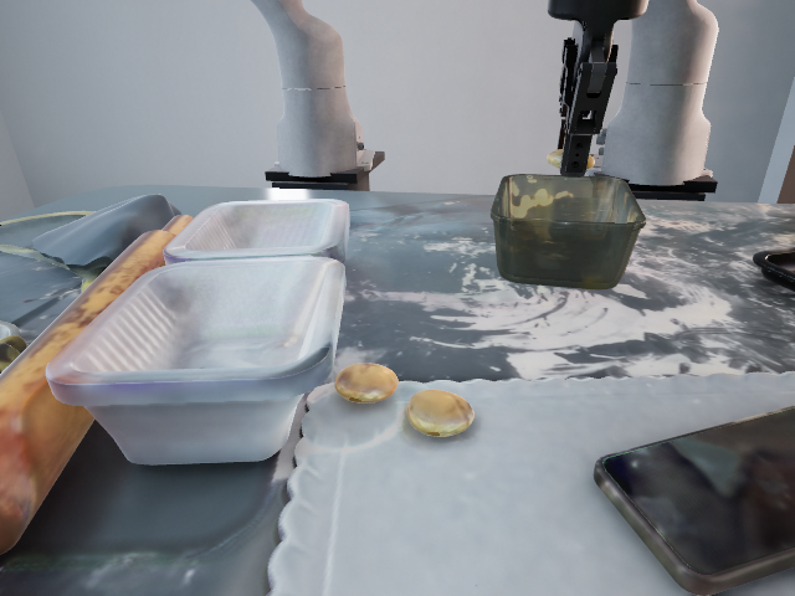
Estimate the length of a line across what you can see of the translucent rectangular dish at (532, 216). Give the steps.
True size ≈ 12.1 cm
Edge pixels: (494, 229), (638, 234)
Size in pixels = √((638 - 494)² + (234 - 229)²) = 144 px
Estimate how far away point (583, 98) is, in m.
0.39
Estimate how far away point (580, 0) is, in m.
0.38
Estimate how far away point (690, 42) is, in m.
0.70
